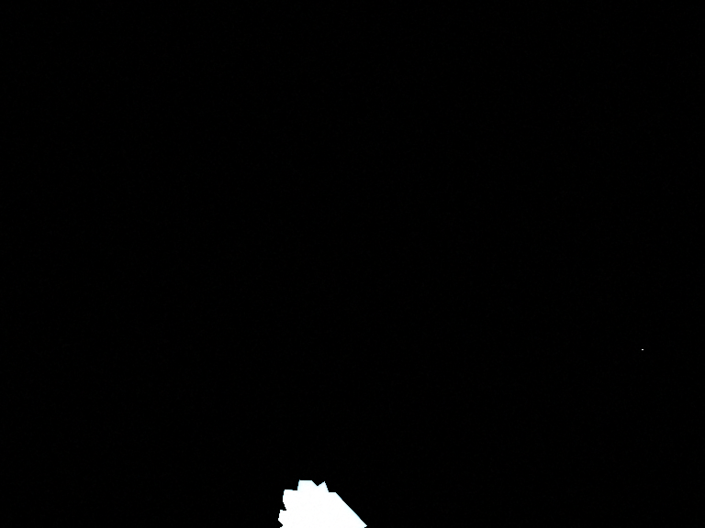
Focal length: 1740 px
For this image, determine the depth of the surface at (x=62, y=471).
10.7 feet
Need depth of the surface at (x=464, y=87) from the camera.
8.4 feet
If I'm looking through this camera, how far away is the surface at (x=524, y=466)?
9.0 feet
